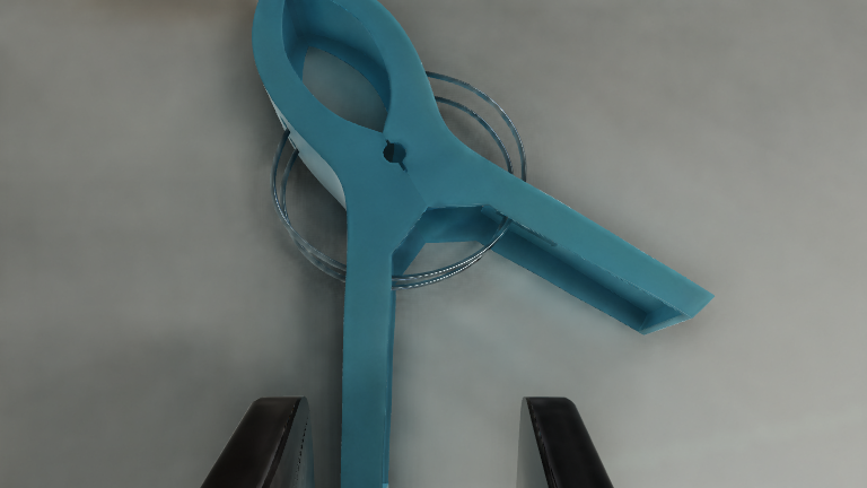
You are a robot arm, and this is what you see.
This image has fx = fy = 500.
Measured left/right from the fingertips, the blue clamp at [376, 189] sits 0.8 cm left.
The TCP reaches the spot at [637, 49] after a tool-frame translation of 6.1 cm right, 6.2 cm up and 9.1 cm forward.
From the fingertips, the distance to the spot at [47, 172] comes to 11.8 cm.
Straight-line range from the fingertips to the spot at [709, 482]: 7.4 cm.
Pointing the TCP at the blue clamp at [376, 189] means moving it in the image up.
